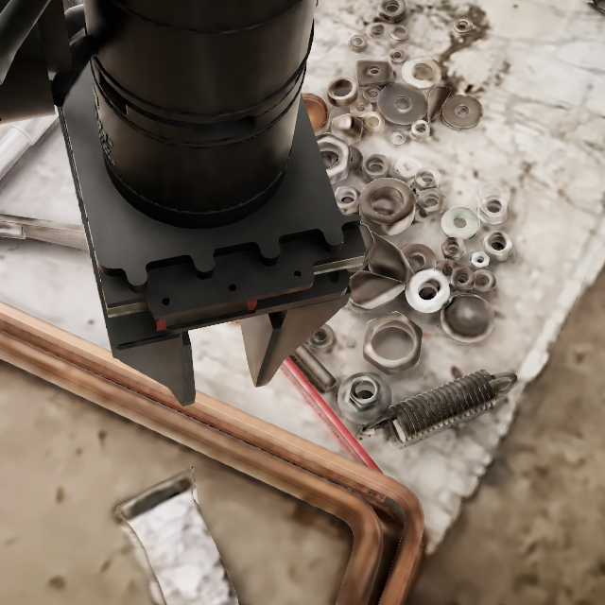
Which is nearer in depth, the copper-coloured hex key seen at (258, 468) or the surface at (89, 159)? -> The surface at (89, 159)
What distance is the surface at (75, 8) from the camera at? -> About 28.1 centimeters
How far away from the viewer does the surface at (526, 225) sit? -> About 48.5 centimeters
